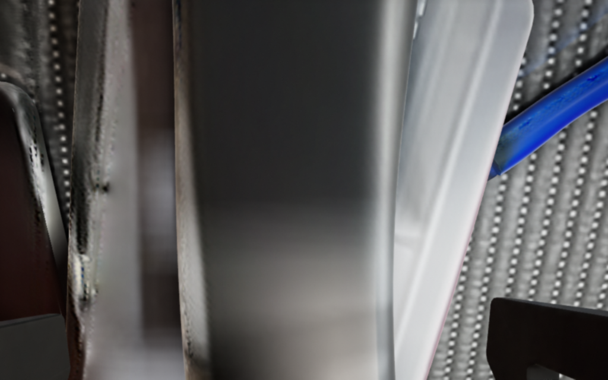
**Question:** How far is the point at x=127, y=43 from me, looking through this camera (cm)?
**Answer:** 10.0

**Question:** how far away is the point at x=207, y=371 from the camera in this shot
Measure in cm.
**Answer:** 9.3

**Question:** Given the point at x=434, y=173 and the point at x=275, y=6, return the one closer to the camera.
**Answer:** point at x=275, y=6

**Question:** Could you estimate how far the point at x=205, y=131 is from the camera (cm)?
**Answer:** 8.3

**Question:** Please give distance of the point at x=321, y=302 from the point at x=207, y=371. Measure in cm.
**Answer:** 3.2

